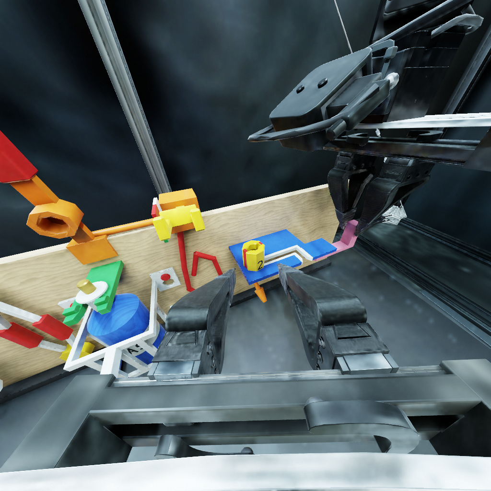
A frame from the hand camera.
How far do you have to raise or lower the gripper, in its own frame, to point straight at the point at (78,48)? Up 20.1 cm.
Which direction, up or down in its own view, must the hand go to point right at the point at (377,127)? Up.
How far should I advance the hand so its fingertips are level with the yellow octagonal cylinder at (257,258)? 2.0 cm.
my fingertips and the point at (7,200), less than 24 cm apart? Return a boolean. False
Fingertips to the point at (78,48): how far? 31.4 cm.
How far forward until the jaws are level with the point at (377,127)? 2.9 cm.
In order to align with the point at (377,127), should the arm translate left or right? Right.
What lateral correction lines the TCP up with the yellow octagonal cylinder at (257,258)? Right 0.3 cm.
